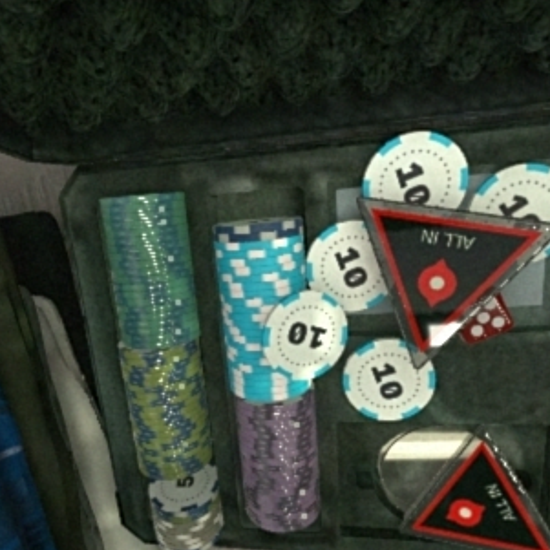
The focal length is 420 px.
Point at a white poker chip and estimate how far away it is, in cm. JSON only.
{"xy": [391, 373], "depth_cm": 18.5}
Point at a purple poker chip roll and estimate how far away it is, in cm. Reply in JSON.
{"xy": [285, 494], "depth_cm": 19.4}
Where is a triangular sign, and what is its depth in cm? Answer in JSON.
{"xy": [461, 247], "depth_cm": 15.3}
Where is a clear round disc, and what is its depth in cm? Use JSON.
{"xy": [419, 465], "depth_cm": 21.0}
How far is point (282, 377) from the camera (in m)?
0.181
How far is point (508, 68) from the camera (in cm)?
14.6
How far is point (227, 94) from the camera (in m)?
0.149
